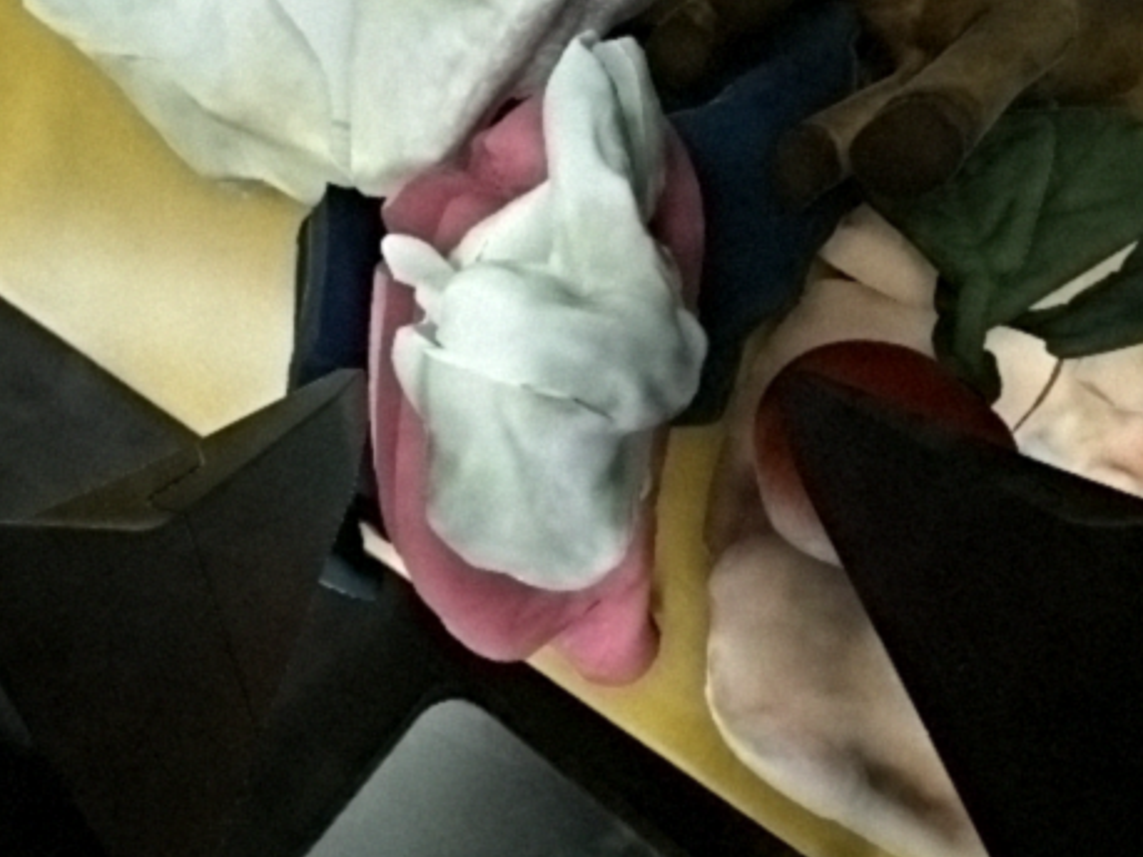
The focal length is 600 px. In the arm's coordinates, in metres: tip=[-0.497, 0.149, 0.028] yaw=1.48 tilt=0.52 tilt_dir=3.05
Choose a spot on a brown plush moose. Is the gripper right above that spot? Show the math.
Brown plush moose: pixel (1094, 46)
Going straight down, the gripper lands at: (556, 394)
Offset right in the image ≈ 0.187 m
Offset up in the image ≈ 0.119 m
Image right, in the arm's axes = (cos(yaw), sin(yaw)) = (cos(1.48), sin(1.48)) = (0.091, 0.996)
Image up, in the arm's axes = (-sin(yaw), cos(yaw)) = (-0.996, 0.091)
Move = offset right * image right + offset up * image up = 0.187 * (0.091, 0.996) + 0.119 * (-0.996, 0.091) = (-0.102, 0.197) m
New position = tip + move = (-0.497, 0.149) + (-0.102, 0.197) = (-0.599, 0.346) m
Distance to move = sqrt((-0.102)^2 + 0.197^2) = 0.222 m
Lined up (within 0.02 m)? 0.222 >= 0.02, so no
